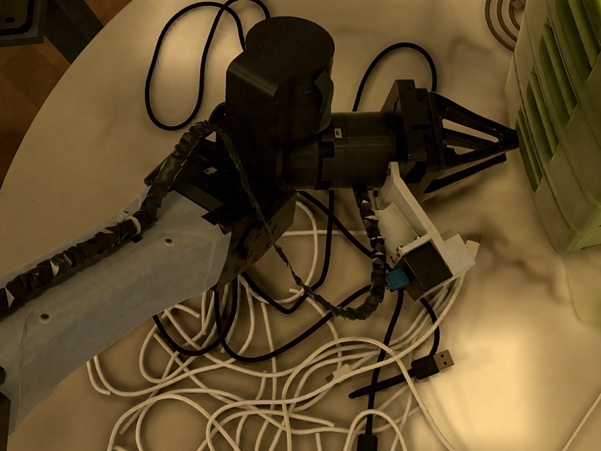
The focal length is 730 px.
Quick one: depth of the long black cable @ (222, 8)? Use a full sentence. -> From where the picture was taken, the long black cable @ (222, 8) is about 0.685 m away.
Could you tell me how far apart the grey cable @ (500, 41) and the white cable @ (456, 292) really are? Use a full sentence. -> A string stretched from the grey cable @ (500, 41) to the white cable @ (456, 292) would measure 0.230 m.
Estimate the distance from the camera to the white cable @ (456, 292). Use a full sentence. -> The camera sees the white cable @ (456, 292) at a depth of 0.572 m.
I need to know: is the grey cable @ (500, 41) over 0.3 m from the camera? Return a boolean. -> true
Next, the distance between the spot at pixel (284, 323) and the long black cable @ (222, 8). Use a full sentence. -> The segment joining the spot at pixel (284, 323) and the long black cable @ (222, 8) has a length of 0.303 m.
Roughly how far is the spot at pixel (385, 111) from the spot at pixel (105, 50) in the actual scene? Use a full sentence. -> In the real scene, the spot at pixel (385, 111) and the spot at pixel (105, 50) are separated by 0.315 m, point to point.
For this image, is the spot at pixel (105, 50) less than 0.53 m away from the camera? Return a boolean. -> false
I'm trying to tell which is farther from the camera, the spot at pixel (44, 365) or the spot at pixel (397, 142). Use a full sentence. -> Of the pair the spot at pixel (44, 365) and the spot at pixel (397, 142), the one farther out is the spot at pixel (397, 142).
